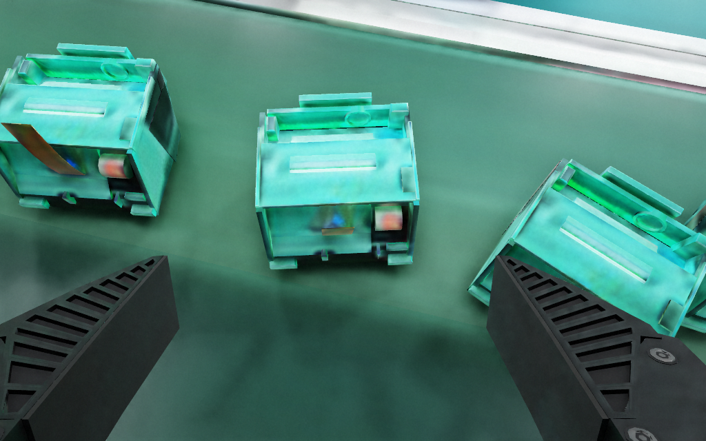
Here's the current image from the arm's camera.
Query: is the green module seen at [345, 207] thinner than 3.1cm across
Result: no
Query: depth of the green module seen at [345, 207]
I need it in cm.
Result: 20.3
